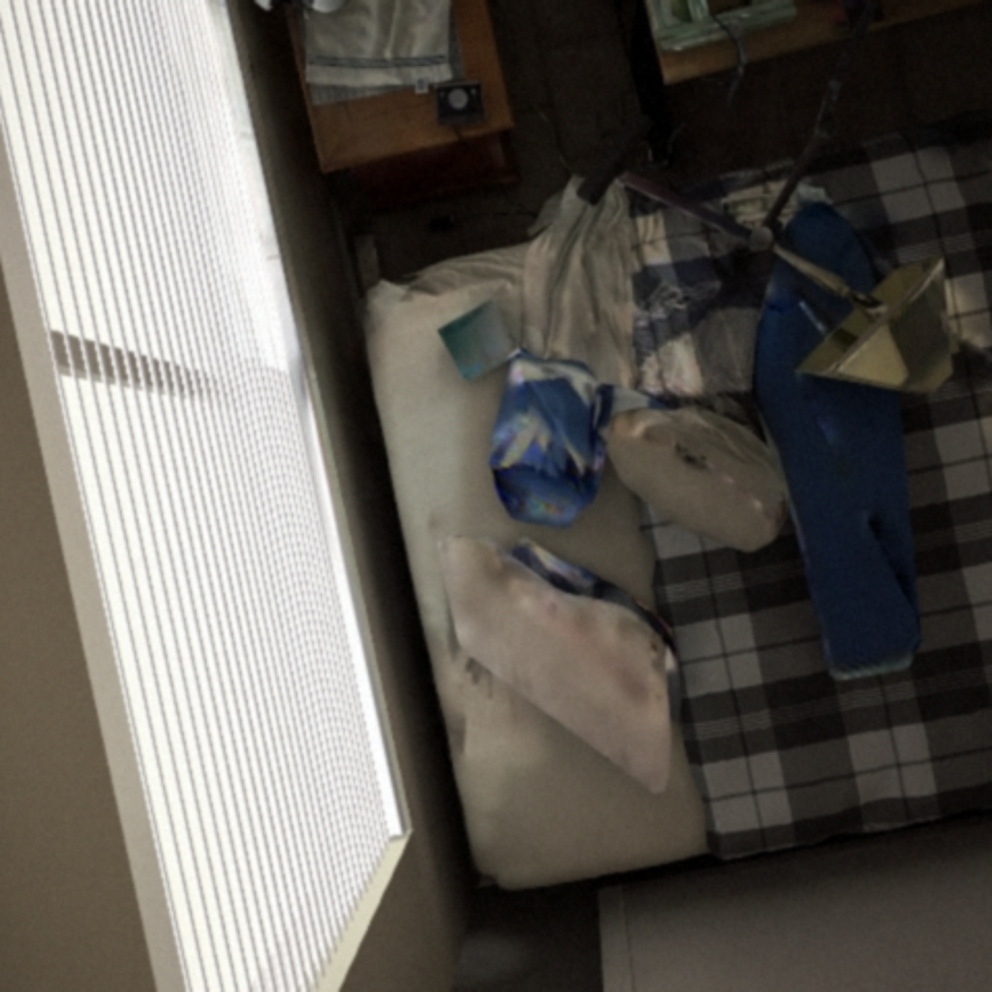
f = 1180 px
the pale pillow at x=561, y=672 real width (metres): 0.24
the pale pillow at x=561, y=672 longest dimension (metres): 0.57
